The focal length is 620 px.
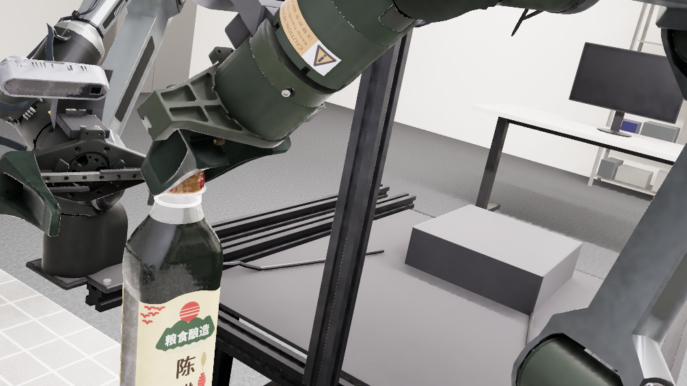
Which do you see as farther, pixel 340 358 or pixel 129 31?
pixel 129 31

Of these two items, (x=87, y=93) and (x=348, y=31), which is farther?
(x=87, y=93)

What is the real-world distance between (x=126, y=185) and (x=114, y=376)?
192 mm

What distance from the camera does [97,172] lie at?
542 mm

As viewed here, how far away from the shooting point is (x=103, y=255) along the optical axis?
768 mm

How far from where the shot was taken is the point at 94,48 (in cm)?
66.5

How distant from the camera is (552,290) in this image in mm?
1037

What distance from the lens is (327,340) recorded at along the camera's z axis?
0.659 metres

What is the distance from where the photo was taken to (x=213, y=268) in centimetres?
43.6

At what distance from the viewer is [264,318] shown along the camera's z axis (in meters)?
0.797

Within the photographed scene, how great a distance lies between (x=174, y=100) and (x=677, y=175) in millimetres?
350

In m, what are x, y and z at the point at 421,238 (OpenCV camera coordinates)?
(0.132, 0.077, 1.043)

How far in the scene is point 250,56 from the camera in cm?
33.8

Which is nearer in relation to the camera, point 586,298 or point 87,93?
point 87,93

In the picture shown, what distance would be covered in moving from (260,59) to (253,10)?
0.096 feet

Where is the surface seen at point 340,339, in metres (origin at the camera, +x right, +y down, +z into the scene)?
(-0.003, 0.160, 0.673)

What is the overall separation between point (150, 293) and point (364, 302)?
51.8 cm

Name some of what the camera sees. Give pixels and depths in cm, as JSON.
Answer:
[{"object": "tall dark seasoning bottle", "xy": [167, 326], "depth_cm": 42.7}]
